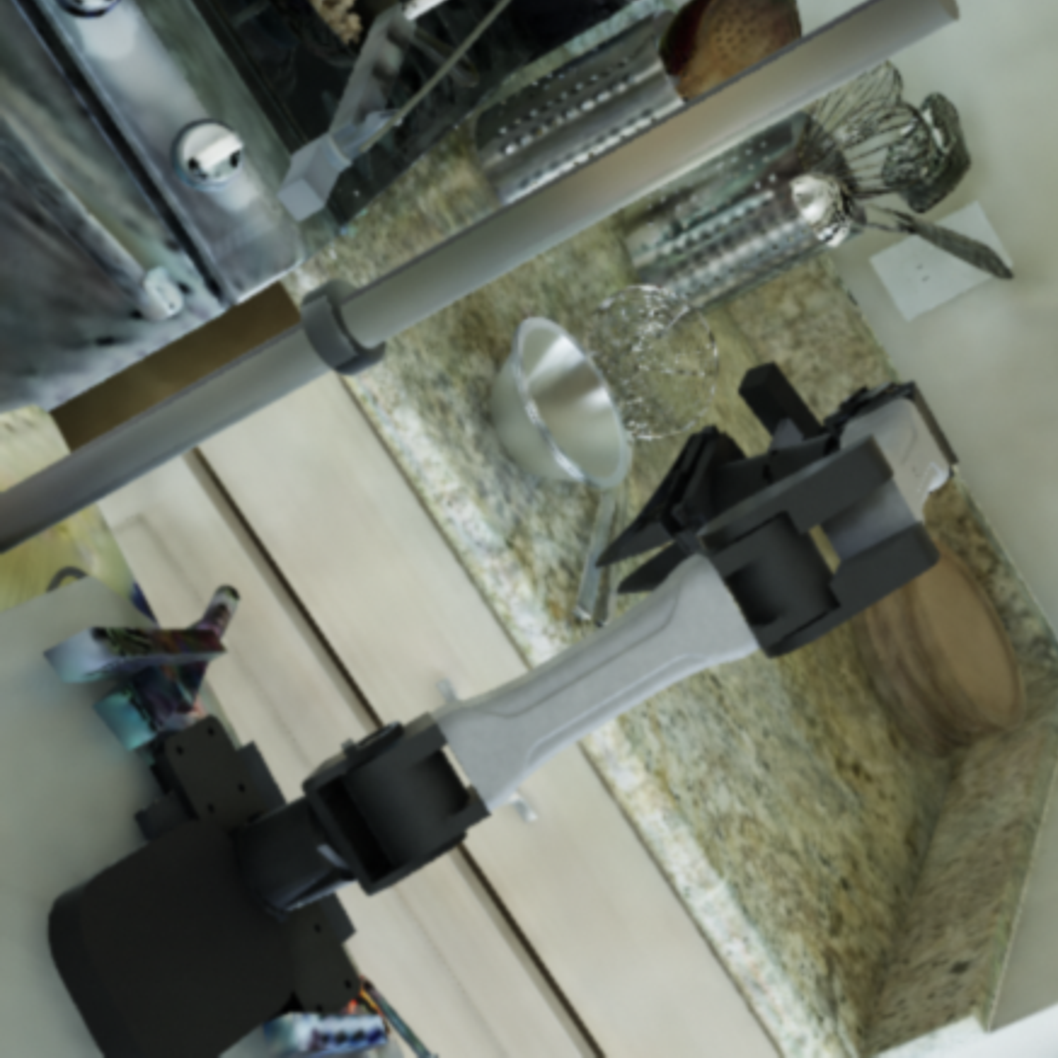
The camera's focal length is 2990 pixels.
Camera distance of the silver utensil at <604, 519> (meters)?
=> Approx. 2.28 m.
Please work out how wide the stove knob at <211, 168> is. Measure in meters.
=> Approx. 0.04 m.
